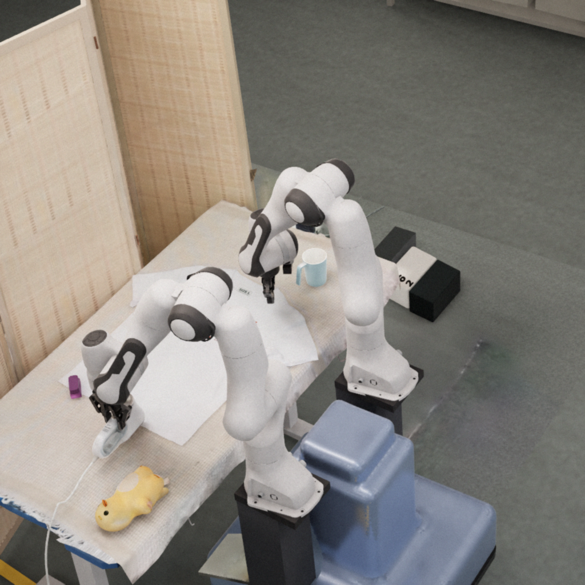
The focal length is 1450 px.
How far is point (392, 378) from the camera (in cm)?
417.6
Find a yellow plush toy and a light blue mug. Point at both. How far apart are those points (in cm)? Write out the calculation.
Yellow plush toy: at (137, 488), depth ~ 394.3 cm
Light blue mug: at (316, 264), depth ~ 454.8 cm
Difference across the image ~ 79.3 cm
Depth difference = 454.8 - 394.3 = 60.5 cm
Distance = sqrt(difference across the image**2 + depth difference**2) = sqrt(79.3**2 + 60.5**2) = 99.7 cm
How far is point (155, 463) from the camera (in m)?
4.115
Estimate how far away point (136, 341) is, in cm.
370.1
